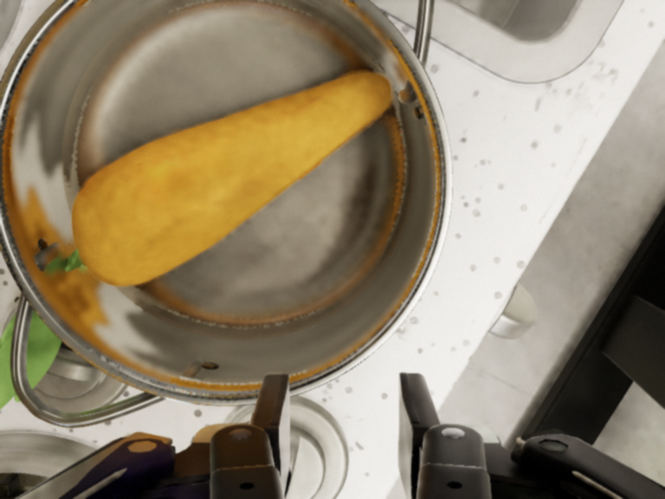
Tell me the distance between the camera and the carrot plush at pixel 145,228.
1. 131 mm 2. 232 mm
Answer: 2
From this vantage point, how far off is pixel 246,33?
1. 266 mm 2. 156 mm
Answer: 1
Is the separation between pixel 259,396 and the camera under 280 mm?
1. No 2. Yes
Answer: 2
What's the distance to pixel 67,165 from the camera position?
1. 130 mm 2. 265 mm 3. 32 mm 4. 64 mm
Answer: 2
Between pixel 21,240 and pixel 468,153, which is nearer the lens?
1. pixel 468,153 2. pixel 21,240
Answer: 2
Report the depth value at pixel 536,120.
1. 61 mm 2. 174 mm 3. 103 mm 4. 292 mm
Answer: 4
